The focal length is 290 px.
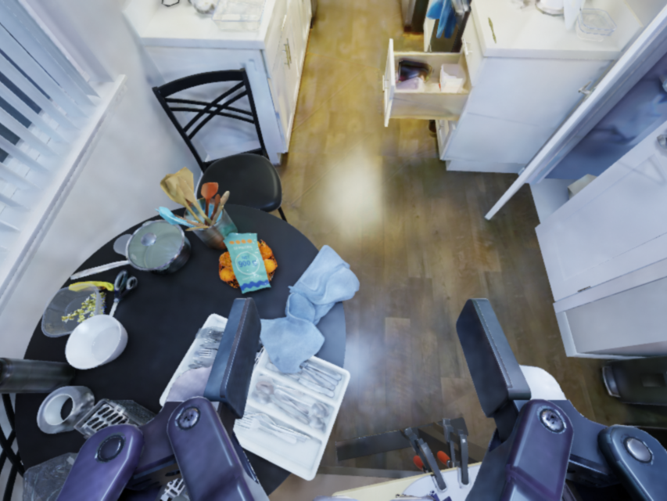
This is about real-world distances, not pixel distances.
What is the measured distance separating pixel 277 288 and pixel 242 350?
961 millimetres

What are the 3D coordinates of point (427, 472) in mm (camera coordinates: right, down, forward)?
(233, 548, 696)

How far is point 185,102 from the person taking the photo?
4.785 ft

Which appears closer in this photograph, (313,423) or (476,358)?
(476,358)

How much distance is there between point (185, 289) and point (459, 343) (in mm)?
1446

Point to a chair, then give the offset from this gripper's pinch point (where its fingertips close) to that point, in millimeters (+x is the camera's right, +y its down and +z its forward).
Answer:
(245, 185), offset (-491, -366, 1448)

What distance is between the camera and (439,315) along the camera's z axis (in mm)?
1701

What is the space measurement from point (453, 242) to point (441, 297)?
40.5 centimetres

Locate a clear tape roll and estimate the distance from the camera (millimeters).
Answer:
[80,408], 850 millimeters

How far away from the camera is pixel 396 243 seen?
6.288ft

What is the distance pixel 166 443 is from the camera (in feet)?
0.260

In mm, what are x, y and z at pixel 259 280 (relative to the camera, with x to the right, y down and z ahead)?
(-255, 107, 997)

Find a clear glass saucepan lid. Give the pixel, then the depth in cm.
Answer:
(159,239), 101.9 cm

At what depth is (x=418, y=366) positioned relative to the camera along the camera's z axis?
62.30 inches

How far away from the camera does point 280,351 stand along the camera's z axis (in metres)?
0.889

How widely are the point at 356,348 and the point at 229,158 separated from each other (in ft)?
4.315

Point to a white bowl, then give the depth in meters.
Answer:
(91, 351), 0.954 meters

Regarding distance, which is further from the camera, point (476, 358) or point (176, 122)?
point (176, 122)

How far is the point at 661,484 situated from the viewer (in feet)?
0.214

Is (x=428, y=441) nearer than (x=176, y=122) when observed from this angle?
Yes

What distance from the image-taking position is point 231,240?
1.059 m

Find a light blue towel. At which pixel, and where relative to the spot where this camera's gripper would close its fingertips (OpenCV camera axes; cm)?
(335, 285), offset (-0.4, 10.7, 86.7)
